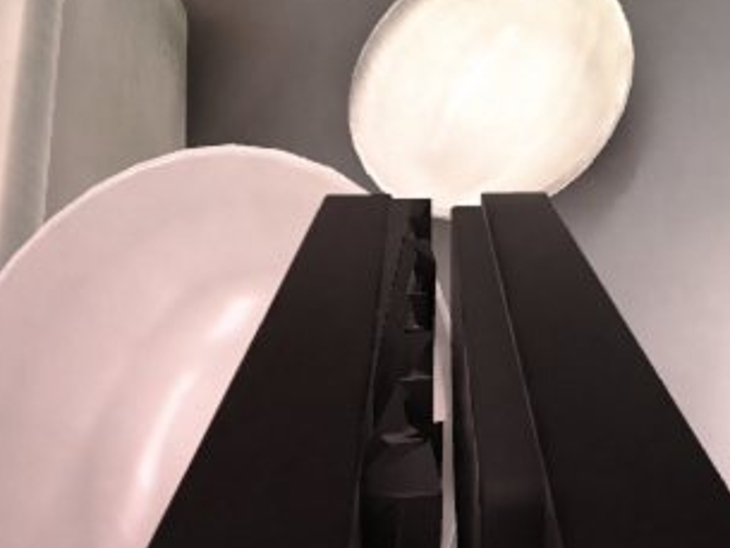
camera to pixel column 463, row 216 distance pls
7.7 cm
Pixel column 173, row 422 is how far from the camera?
12.8 cm
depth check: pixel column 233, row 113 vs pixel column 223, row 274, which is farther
pixel column 233, row 113
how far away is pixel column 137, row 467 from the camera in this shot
12.7 cm
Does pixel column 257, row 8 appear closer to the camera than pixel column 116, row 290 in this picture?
no
